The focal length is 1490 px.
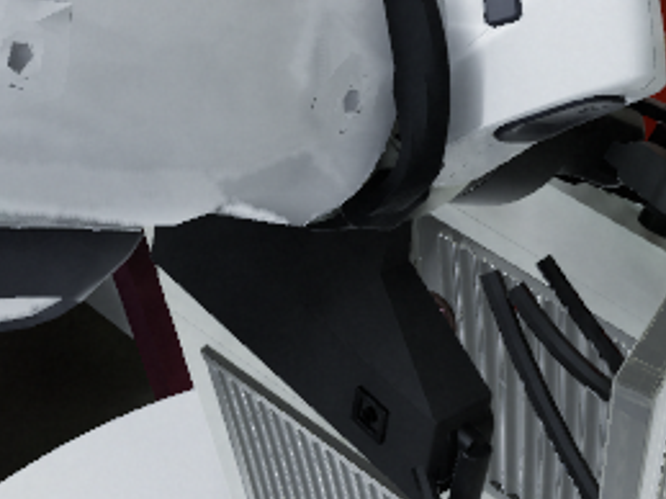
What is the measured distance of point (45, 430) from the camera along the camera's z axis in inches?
83.62

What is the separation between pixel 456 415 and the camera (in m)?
0.396

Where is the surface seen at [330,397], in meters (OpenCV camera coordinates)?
(-0.001, 0.042, 0.428)

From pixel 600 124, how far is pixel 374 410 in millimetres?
108

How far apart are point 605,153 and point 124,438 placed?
819mm

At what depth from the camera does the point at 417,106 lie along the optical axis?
1.120ft

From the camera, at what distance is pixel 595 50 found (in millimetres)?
343

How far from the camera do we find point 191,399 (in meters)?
1.218

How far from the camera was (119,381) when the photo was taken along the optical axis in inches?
85.23

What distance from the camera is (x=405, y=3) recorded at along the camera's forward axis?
34.3 centimetres

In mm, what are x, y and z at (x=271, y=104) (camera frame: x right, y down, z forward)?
(-13, -31, 319)

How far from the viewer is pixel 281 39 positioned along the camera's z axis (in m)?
0.317

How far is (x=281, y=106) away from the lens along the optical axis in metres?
0.322

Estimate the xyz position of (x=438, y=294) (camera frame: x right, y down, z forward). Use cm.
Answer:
(4.7, 2.0, 66.7)

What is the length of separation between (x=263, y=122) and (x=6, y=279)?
73mm
